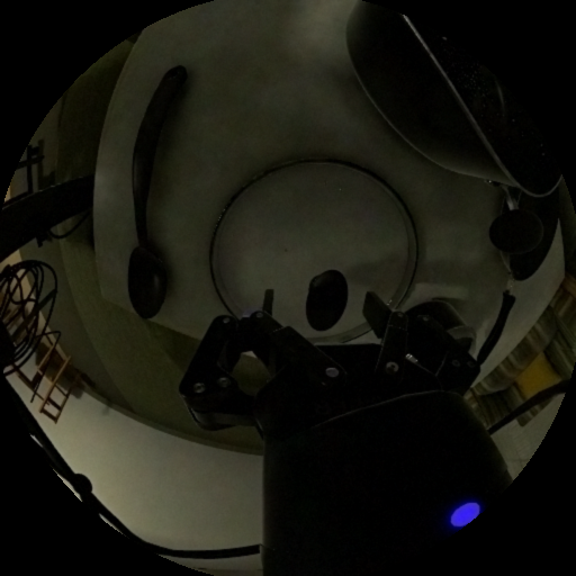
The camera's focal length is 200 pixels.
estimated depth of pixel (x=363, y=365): 8 centimetres.
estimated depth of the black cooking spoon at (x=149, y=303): 23 centimetres.
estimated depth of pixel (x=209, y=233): 20 centimetres.
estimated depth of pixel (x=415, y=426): 3 centimetres.
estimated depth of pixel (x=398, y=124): 11 centimetres.
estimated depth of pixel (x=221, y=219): 18 centimetres.
